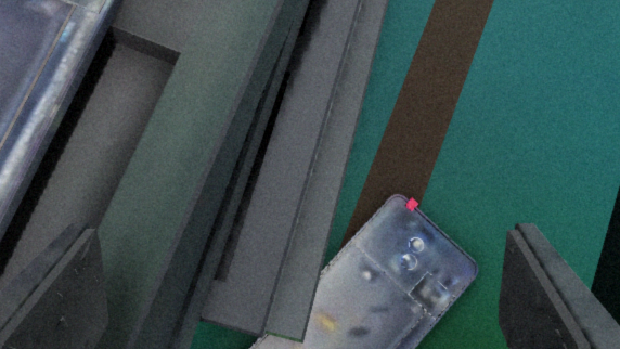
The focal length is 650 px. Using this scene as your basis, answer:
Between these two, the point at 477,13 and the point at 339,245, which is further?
the point at 477,13

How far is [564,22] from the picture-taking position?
46.4 cm

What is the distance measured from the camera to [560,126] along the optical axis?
1.463 ft

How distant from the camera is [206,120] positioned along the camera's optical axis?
0.191 m

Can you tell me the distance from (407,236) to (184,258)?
23.8cm

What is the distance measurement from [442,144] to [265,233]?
19.4 cm

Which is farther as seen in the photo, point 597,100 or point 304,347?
point 597,100

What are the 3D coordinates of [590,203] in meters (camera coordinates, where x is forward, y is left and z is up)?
(0.434, -0.189, -0.019)

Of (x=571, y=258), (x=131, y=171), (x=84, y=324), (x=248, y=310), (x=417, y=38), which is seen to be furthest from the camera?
(x=417, y=38)

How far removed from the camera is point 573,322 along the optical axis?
10.6cm

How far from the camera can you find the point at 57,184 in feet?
0.641

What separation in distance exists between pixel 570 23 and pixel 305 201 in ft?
0.875

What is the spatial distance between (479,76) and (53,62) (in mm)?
329

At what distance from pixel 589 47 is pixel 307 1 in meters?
0.257

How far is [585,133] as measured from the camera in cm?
44.5

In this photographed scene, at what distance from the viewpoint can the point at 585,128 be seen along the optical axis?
446mm

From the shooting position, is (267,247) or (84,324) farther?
(267,247)

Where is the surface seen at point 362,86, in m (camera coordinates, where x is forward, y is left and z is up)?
(0.339, -0.027, 0.046)

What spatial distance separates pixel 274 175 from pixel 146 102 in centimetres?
9.9

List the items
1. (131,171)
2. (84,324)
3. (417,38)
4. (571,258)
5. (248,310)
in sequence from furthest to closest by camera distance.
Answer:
(417,38) → (571,258) → (248,310) → (131,171) → (84,324)

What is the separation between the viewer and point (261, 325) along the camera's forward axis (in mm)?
277

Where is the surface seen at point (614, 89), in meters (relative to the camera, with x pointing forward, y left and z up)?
(0.454, -0.215, 0.060)

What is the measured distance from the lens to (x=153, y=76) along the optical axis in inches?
8.04
